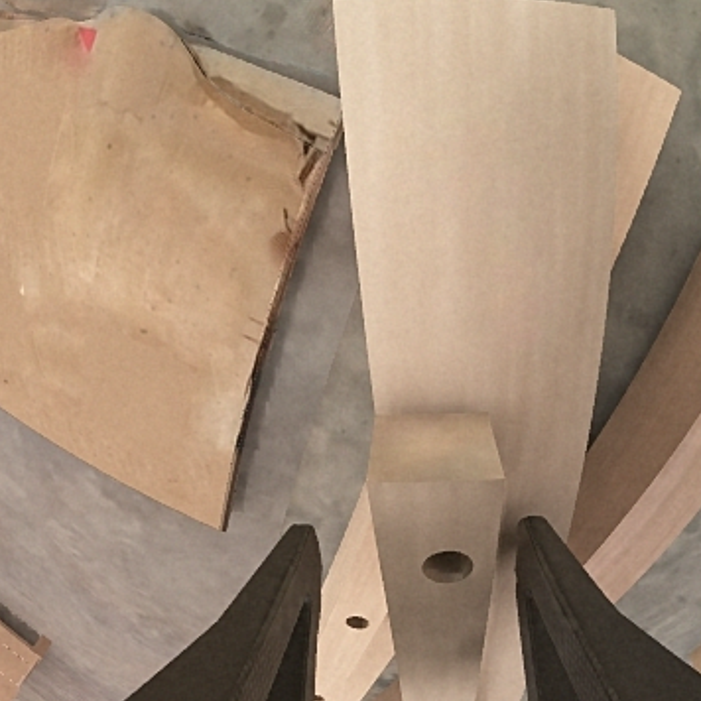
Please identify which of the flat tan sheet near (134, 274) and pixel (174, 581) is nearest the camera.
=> the flat tan sheet near (134, 274)
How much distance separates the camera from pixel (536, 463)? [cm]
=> 9.0 cm
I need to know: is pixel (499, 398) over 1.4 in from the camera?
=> yes
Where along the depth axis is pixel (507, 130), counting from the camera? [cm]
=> 6.6 cm
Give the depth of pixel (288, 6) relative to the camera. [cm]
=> 75.5 cm
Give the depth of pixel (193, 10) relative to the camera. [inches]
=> 30.6 in
